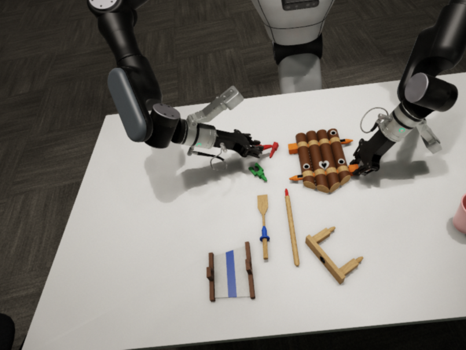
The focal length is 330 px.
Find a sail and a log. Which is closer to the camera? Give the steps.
Sail: pixel (232, 267), depth ≈ 72.8 cm
Log: pixel (297, 147), depth ≈ 89.8 cm
Compare the depths: 72.8 < 89.8
Closer: sail
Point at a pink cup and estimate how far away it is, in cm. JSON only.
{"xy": [463, 220], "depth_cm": 69.3}
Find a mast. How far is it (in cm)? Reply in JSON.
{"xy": [292, 239], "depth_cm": 74.7}
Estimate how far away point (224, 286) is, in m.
0.704
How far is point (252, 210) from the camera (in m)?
0.816
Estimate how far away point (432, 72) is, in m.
0.682
